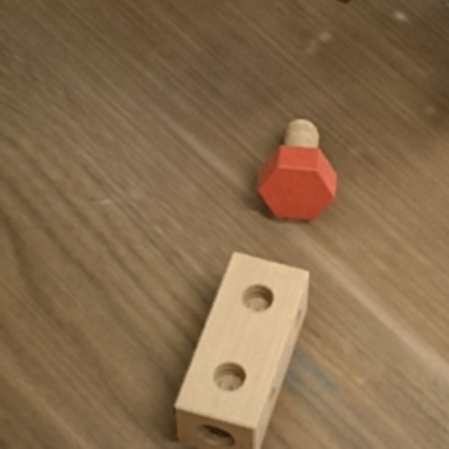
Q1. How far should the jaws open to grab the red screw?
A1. Best guess: 26 mm.

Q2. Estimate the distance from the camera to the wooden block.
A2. Maybe 494 mm.

